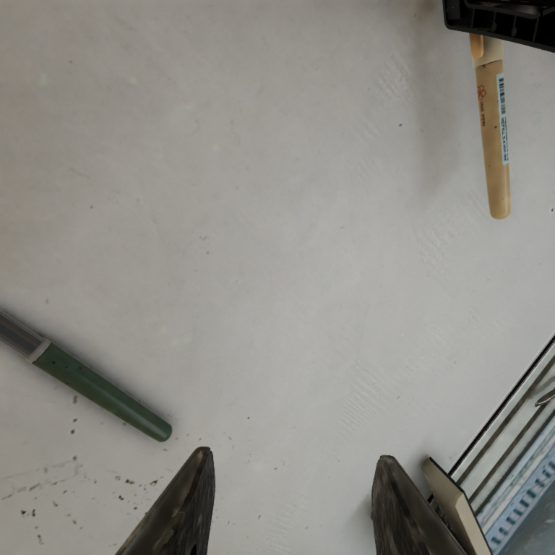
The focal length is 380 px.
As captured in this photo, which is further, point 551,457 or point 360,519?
point 551,457

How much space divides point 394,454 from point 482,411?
3.42 inches

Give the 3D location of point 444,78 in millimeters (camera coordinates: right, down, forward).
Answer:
(97, -116, 223)

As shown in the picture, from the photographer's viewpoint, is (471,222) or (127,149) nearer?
(127,149)

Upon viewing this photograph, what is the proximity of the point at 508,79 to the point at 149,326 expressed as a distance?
0.26 m

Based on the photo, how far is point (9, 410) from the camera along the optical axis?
184 millimetres

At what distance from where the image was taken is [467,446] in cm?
32.0

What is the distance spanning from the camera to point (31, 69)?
0.15m

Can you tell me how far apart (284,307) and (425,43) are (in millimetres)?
167

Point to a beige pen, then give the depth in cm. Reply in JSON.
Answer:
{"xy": [491, 127], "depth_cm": 19.6}

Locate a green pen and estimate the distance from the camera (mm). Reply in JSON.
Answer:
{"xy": [118, 402], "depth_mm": 191}

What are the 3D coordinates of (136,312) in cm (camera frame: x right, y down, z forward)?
(-7.1, 1.8, 19.4)

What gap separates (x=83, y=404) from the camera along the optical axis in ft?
0.65

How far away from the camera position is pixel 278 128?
0.20 m

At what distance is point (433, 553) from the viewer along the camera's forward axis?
0.06 m

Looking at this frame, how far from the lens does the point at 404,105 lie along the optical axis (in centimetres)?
21.8

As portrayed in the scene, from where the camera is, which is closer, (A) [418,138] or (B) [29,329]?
(B) [29,329]

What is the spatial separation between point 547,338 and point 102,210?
1.142ft

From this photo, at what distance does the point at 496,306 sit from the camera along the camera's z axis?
288mm
